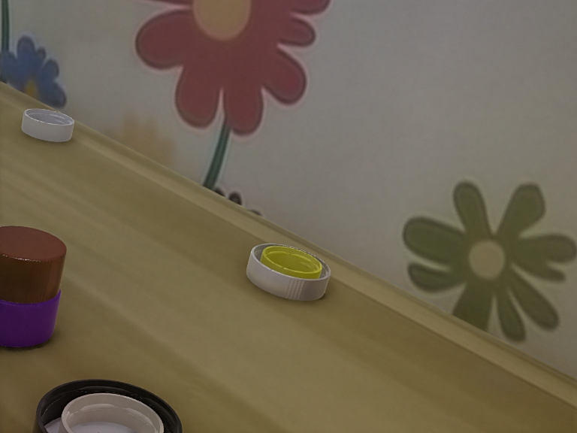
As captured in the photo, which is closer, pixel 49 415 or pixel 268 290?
pixel 49 415

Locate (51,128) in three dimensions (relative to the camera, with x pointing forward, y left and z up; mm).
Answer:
(531, 143, 53)

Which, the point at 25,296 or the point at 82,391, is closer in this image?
the point at 82,391

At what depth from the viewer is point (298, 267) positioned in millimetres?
438

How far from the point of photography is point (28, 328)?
1.006 ft

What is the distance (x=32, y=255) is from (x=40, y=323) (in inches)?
1.02

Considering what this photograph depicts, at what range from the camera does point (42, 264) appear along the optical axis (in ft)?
0.986

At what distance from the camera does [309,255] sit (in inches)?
17.07

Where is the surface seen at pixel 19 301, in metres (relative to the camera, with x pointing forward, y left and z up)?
(0.302, 0.092, -0.029)

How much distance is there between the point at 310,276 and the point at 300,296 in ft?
0.035

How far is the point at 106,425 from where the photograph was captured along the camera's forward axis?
0.903 feet

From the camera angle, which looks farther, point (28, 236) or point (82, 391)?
point (28, 236)

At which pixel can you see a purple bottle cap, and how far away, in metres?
[22, 325], 0.305 metres

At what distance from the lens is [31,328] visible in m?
0.308

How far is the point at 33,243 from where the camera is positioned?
1.017 ft

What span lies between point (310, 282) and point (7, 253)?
155 millimetres

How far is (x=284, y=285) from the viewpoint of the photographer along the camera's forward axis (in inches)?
16.03
